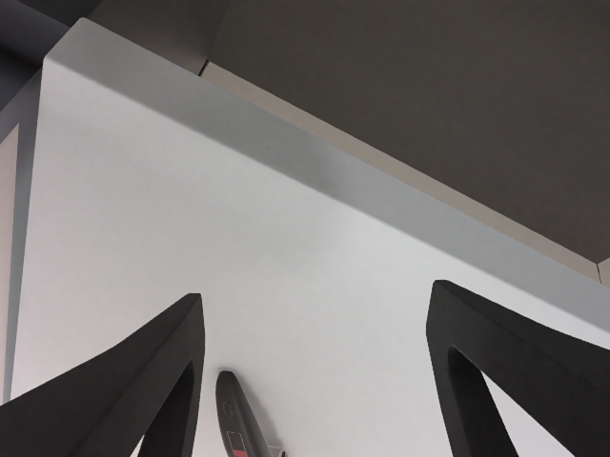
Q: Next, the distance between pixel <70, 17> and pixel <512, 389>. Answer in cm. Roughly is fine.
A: 19
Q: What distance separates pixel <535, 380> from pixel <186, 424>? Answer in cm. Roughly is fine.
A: 6
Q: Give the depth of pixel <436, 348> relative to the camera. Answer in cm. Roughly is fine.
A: 11
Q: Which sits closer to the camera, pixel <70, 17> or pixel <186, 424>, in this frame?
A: pixel <186, 424>
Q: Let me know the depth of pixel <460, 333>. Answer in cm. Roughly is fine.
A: 9
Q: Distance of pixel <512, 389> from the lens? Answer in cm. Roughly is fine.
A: 7
